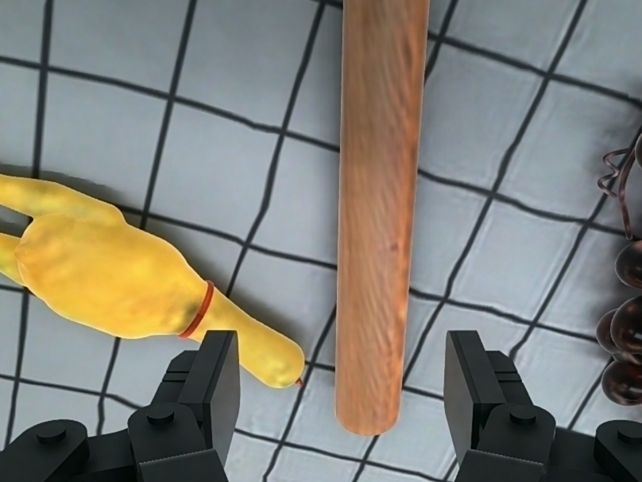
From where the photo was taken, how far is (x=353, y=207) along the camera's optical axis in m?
0.255

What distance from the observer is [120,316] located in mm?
273

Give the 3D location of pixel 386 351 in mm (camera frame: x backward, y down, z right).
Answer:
(-284, 40, 24)

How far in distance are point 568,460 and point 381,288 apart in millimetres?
131

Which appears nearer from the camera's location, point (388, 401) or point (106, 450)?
point (106, 450)

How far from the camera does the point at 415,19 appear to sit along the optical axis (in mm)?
223

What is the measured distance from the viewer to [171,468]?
0.406ft

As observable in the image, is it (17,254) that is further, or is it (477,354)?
(17,254)

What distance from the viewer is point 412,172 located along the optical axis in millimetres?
251

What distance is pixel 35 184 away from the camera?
0.894ft

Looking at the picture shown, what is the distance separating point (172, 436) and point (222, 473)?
0.074 feet

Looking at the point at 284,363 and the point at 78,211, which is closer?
the point at 78,211

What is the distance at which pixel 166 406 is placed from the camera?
0.149 meters

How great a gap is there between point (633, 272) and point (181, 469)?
0.200 metres

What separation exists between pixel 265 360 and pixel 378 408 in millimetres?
46

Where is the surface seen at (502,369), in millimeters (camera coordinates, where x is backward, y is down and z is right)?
(-174, 28, 40)

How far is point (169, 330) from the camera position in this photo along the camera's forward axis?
0.939 ft
